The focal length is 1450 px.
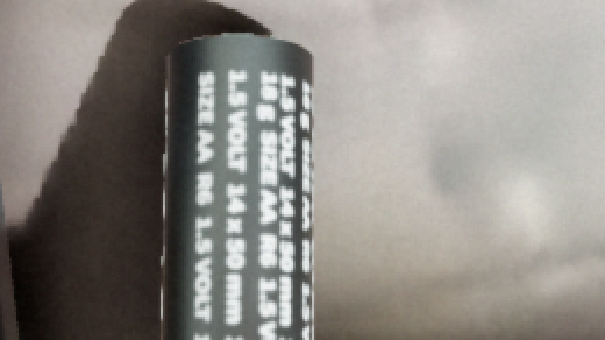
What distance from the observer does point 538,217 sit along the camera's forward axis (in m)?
0.15

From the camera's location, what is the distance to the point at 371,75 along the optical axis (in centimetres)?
14.7

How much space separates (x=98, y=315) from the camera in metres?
0.16

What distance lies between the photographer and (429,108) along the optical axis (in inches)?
5.84

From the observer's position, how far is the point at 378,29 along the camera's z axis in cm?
14.5

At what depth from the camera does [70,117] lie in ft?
0.49

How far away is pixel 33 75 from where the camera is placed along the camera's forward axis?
0.15 meters

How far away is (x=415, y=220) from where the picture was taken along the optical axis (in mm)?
153

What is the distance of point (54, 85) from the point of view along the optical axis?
0.15 metres
